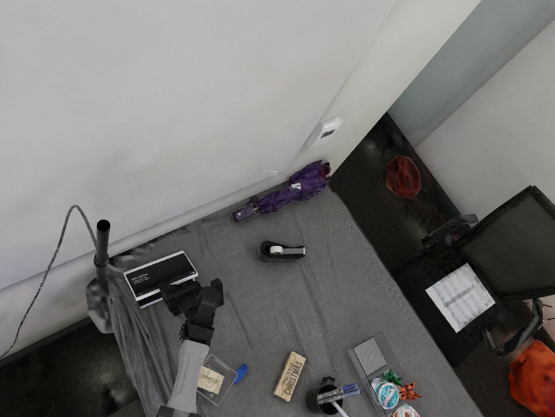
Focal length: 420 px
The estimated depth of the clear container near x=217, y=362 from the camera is 1.21 meters.
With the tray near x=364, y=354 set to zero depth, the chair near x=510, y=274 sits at 0.53 meters.
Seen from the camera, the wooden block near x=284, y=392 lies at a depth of 1.26 meters.
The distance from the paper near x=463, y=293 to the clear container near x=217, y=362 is 1.30 meters.
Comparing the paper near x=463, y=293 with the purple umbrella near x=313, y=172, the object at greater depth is the paper.
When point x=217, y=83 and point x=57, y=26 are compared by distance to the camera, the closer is point x=57, y=26.
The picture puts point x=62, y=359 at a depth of 1.77 meters.
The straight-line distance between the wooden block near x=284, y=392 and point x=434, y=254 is 1.12 meters.
